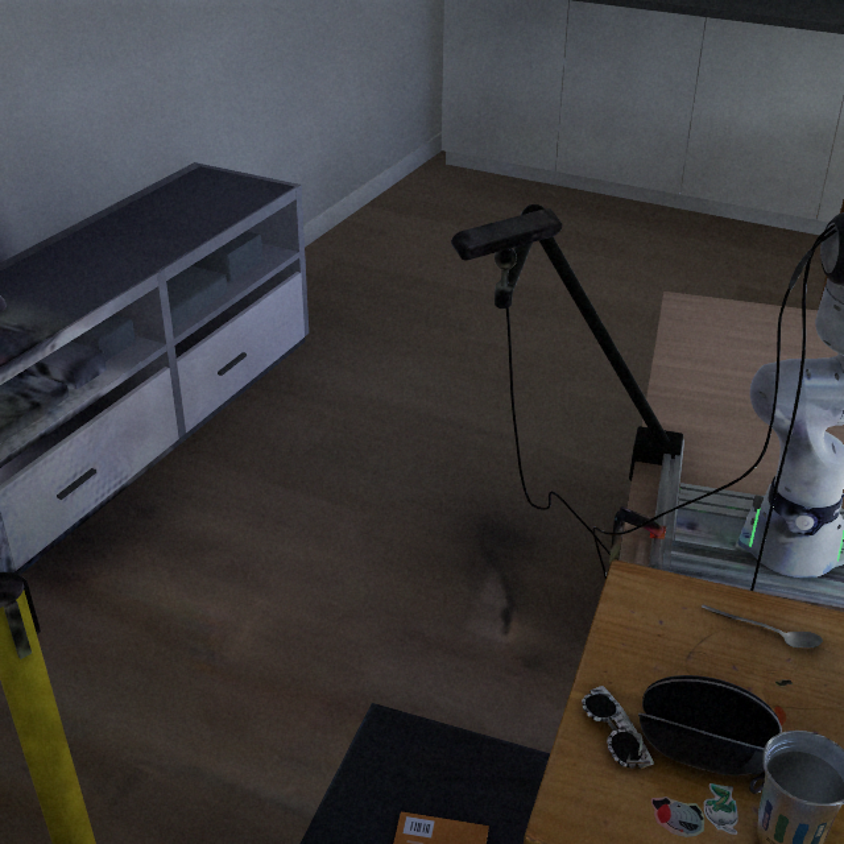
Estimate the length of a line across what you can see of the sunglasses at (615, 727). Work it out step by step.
Real size ~ 11.8 cm
Edges: (592, 689), (640, 768)
Apparent size = sqrt((640 - 592)**2 + (768 - 689)**2) = 92 px
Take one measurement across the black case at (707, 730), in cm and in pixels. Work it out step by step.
Real size ~ 10.8 cm
Edges: (692, 767), (728, 681)
Apparent size = sqrt((728 - 692)**2 + (767 - 681)**2) = 93 px
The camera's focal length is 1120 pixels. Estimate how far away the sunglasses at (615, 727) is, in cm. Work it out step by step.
Distance = focal length * real size / apparent size = 1120 * 11.8 / 92 = 143.7 cm
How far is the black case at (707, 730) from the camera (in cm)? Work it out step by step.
Distance = focal length * real size / apparent size = 1120 * 10.8 / 93 = 130.1 cm
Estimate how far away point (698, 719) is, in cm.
136.9
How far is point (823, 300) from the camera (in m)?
1.68
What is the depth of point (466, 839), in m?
1.84
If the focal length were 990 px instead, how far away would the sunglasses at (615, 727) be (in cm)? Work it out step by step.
Distance = focal length * real size / apparent size = 990 * 11.8 / 92 = 127.0 cm
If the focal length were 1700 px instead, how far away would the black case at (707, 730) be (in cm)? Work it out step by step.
Distance = focal length * real size / apparent size = 1700 * 10.8 / 93 = 197.4 cm
